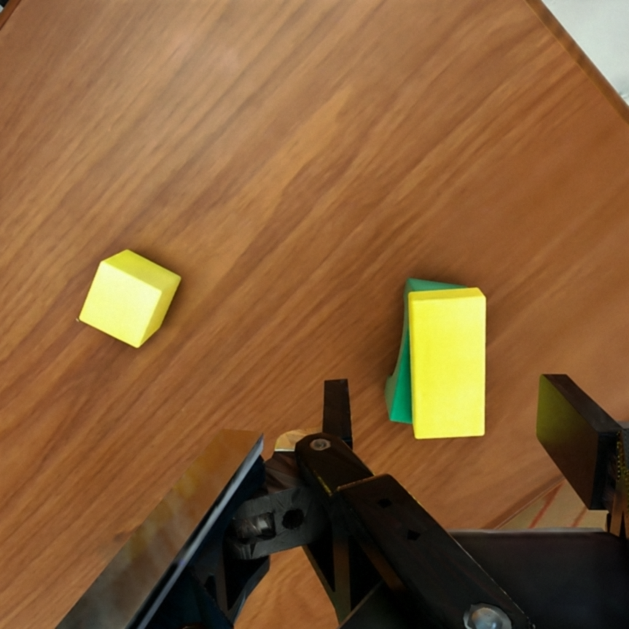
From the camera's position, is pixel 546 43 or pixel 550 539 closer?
pixel 550 539

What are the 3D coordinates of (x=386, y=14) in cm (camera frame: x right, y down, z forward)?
(2.9, -12.3, 22.0)

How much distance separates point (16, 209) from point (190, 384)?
0.378 feet

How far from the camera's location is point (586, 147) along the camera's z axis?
23.1cm

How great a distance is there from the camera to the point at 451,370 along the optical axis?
8.47 inches

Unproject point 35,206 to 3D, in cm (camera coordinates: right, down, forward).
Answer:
(-12.9, -5.0, 24.9)

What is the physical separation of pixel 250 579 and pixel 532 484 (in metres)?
0.212

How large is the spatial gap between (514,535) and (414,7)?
8.11 inches

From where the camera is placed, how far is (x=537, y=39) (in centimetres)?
22.0

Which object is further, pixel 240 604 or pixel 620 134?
pixel 620 134

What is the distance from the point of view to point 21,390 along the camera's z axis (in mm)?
276

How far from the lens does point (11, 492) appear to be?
29.4 cm

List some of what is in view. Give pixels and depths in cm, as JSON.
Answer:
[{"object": "yellow cube building block", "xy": [137, 304], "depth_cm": 22.8}, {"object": "yellow flat building block", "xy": [436, 323], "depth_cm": 21.0}]

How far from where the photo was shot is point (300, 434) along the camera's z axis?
13.7cm

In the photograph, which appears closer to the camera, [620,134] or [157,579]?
[157,579]

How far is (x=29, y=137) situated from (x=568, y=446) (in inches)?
9.67

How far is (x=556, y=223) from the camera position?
0.791ft

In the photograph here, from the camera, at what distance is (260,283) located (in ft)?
0.836
